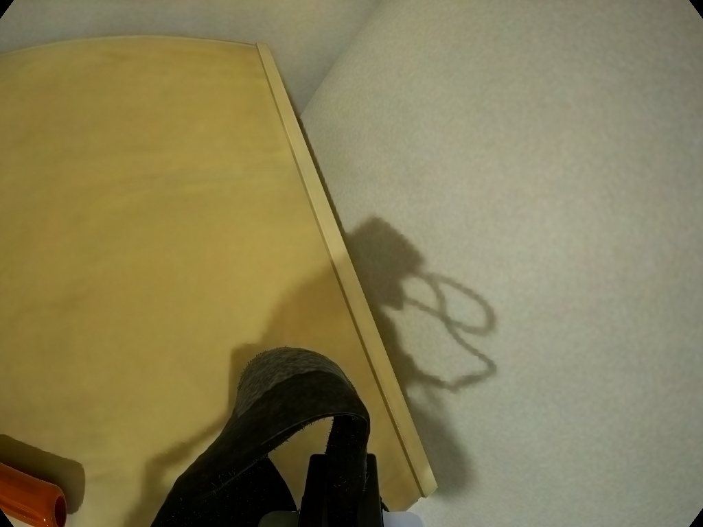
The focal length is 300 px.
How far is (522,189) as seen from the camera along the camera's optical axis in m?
0.214

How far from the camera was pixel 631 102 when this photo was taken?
0.403ft

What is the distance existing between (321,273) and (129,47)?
339 mm

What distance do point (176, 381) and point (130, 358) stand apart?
0.106 ft

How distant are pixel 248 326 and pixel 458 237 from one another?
0.671 feet

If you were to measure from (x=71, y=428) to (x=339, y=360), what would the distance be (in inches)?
7.58

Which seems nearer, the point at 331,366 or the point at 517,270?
the point at 331,366

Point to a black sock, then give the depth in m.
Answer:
(218,477), 0.055 m

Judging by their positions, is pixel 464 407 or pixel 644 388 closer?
pixel 644 388

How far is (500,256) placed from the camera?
0.785 feet

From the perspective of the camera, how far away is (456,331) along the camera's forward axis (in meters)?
0.284

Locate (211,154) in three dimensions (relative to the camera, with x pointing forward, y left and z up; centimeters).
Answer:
(21.6, 11.7, 9.1)

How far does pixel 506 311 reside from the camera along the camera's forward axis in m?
0.238

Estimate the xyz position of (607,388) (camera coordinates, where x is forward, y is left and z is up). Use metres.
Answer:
(0.160, -0.207, -0.102)

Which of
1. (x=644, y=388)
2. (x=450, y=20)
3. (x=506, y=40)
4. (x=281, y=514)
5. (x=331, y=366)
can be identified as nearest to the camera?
(x=281, y=514)

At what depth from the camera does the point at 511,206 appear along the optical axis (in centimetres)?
22.4

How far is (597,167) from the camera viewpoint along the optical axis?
159 millimetres

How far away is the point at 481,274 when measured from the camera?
10.10 inches
